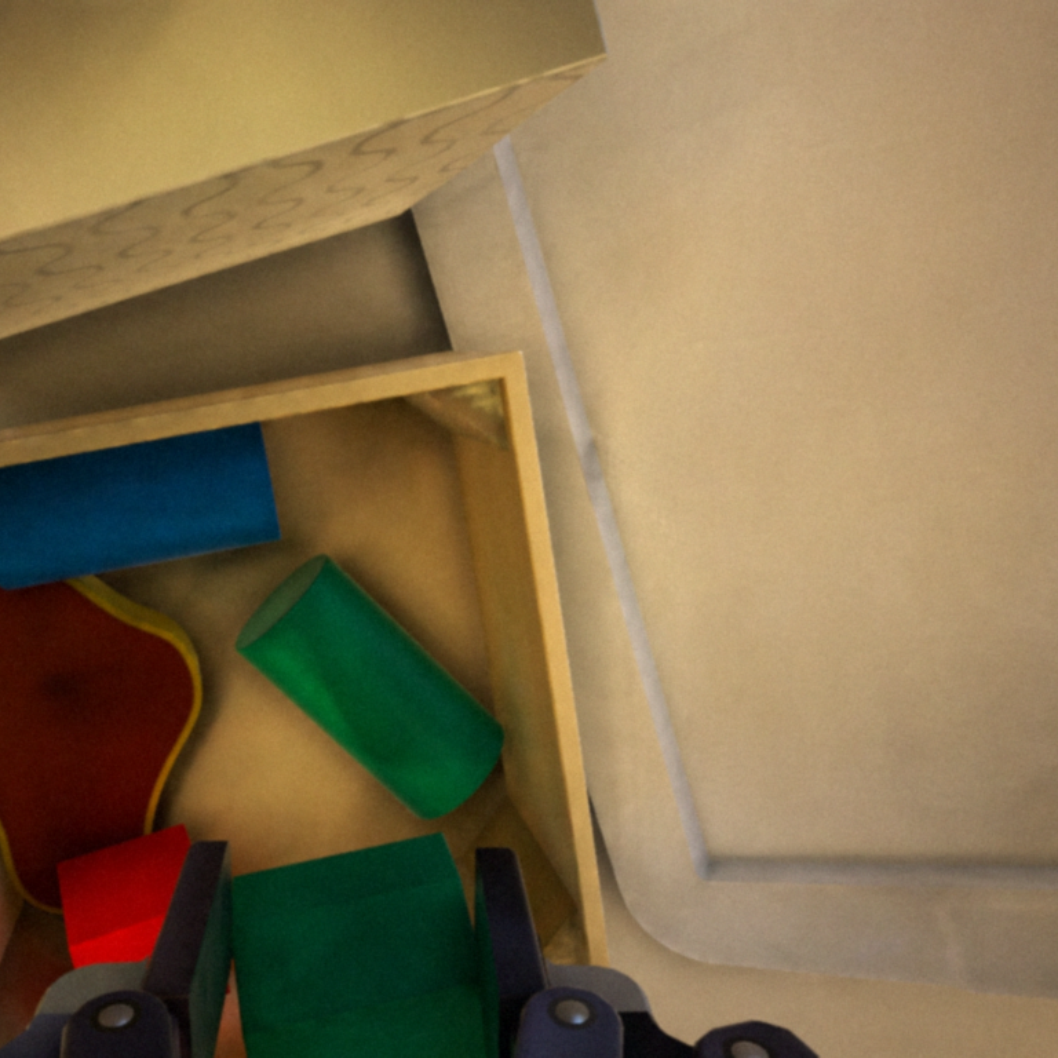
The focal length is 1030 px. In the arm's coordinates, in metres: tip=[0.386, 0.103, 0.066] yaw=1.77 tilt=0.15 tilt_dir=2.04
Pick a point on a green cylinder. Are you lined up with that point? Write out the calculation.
Green cylinder: at (383, 733)
Going straight down, the gripper lands at: (315, 713)
Error right in the image ≈ 0.013 m
Error up in the image ≈ 0.004 m
Image right, in the arm's axes = (cos(yaw), sin(yaw)) = (cos(1.77), sin(1.77)) = (-0.198, 0.980)
Image up, in the arm's axes = (-sin(yaw), cos(yaw)) = (-0.980, -0.198)
Move = error right × image right + error up × image up = 0.013 × (-0.198, 0.980) + 0.004 × (-0.980, -0.198) = (-0.006, 0.012) m
New position = tip + move = (0.386, 0.103) + (-0.006, 0.012) = (0.380, 0.115) m
Length of the move = √((-0.006)² + 0.012²) = 0.013 m
Lined up (within 0.02 m)? 0.013 < 0.02, so yes
